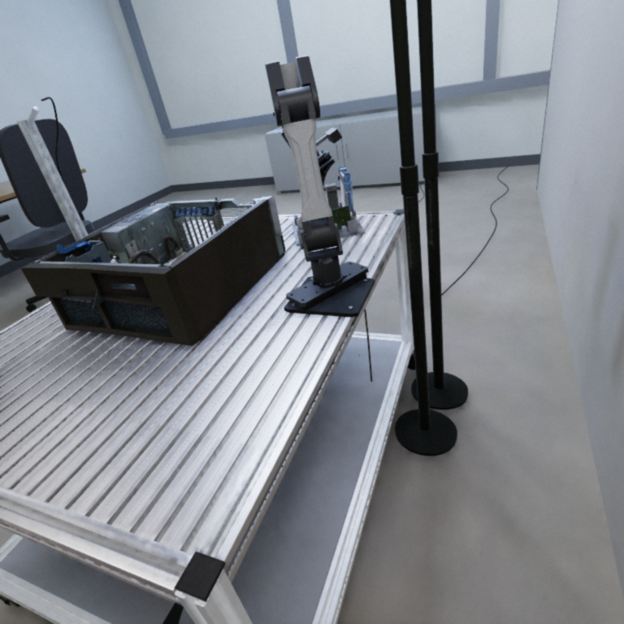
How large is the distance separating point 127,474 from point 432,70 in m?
1.07

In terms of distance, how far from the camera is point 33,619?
107.2cm

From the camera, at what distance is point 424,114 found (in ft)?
3.41

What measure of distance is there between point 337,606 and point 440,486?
48.7cm

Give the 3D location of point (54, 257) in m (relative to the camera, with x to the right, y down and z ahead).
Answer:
(-0.617, -0.132, 0.975)

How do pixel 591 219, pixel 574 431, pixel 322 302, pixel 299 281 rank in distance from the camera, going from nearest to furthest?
pixel 322 302
pixel 299 281
pixel 574 431
pixel 591 219

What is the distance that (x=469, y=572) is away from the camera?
0.99 meters

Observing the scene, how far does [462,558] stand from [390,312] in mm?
1194

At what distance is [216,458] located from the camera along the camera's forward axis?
58.0 cm

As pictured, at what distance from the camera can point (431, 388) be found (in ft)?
4.92

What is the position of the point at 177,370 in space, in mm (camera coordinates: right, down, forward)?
(-259, 112, 782)

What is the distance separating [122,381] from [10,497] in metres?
0.25

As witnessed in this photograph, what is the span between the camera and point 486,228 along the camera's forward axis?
271.8cm

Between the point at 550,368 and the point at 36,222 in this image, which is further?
the point at 36,222

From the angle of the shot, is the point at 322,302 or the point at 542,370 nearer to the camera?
the point at 322,302

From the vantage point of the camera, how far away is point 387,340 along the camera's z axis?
63.08 inches

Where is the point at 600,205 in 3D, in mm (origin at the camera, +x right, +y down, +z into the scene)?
(914, -335, 1285)

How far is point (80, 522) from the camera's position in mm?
527

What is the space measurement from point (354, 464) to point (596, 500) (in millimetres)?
652

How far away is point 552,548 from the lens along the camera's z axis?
3.313ft

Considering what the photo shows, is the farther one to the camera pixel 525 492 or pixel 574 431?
pixel 574 431

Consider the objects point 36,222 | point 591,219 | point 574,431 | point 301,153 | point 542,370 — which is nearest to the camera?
point 301,153

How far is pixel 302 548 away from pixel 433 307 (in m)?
0.79
